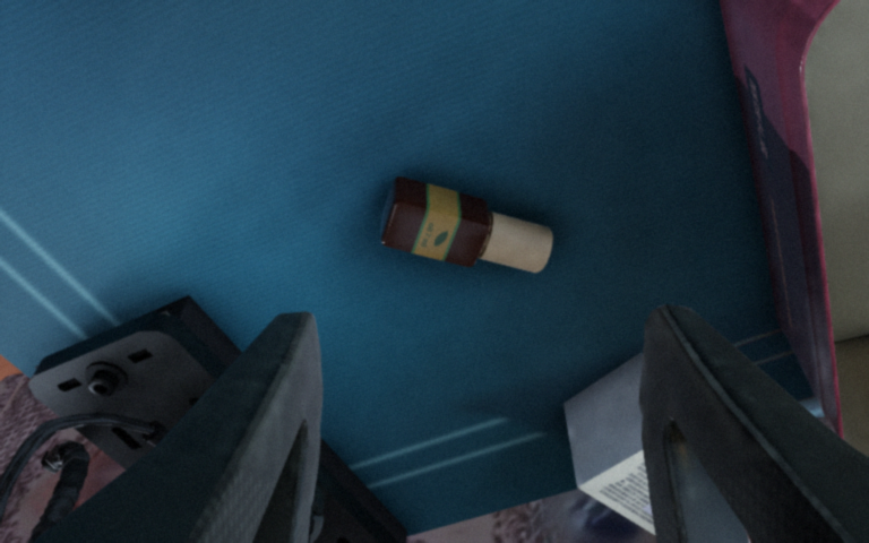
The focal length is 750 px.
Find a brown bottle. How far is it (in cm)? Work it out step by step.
Pixel: (420, 225)
Edge pixels: (383, 208), (486, 236)
Size in the image = sqrt((486 - 383)^2 + (236 - 208)^2) = 107 px
Real size: about 3.7 cm
Distance = focal length * real size / size in the image = 750 * 3.7 / 107 = 25.9 cm
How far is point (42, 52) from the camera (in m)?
0.233
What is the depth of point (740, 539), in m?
0.089
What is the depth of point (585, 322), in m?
0.301
